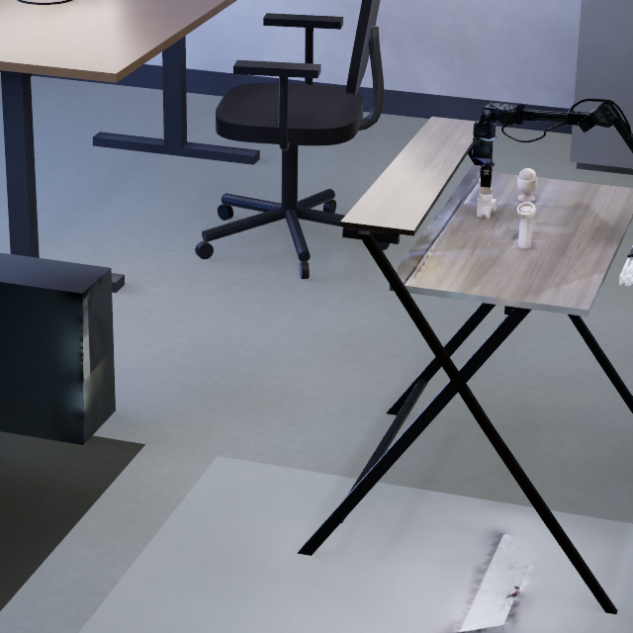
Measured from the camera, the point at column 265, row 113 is 20 ft away.
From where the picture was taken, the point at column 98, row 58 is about 19 ft away.
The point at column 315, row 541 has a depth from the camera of 15 ft.
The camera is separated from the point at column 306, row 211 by 20 ft.
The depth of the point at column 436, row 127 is 15 ft.
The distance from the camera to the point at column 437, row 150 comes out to 15 ft.
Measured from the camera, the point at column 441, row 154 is 15 ft away.
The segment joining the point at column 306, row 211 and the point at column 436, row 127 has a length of 5 ft.
